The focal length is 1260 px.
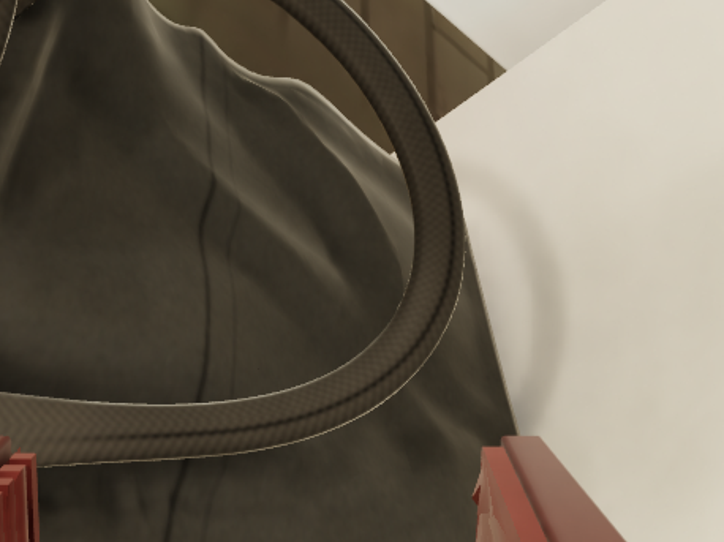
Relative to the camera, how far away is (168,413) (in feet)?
0.794

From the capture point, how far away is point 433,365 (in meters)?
0.342

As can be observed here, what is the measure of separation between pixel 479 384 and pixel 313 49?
47.8 cm

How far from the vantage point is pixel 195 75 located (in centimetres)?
35.2

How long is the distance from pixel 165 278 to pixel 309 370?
0.047 m

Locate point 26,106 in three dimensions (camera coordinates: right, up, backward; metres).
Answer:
(-0.075, 0.037, -0.282)

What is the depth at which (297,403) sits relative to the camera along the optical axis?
252 millimetres

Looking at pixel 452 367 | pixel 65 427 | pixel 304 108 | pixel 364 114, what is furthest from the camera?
pixel 364 114

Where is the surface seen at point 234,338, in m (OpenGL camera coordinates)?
(-0.029, -0.016, -0.290)

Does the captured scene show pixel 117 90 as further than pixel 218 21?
No

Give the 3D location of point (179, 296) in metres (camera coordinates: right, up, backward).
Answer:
(-0.041, -0.006, -0.284)

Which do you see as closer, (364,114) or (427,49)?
(364,114)

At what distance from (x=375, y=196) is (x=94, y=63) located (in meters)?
0.096

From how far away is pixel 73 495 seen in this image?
0.245 meters

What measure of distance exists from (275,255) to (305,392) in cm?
7.4

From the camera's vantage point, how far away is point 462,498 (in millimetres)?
310

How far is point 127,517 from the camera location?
0.822 ft

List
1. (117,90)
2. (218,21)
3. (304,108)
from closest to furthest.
(117,90) → (304,108) → (218,21)

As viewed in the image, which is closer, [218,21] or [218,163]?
[218,163]

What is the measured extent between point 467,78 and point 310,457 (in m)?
0.703

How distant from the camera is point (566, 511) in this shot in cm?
9.8

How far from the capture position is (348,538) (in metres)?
0.279
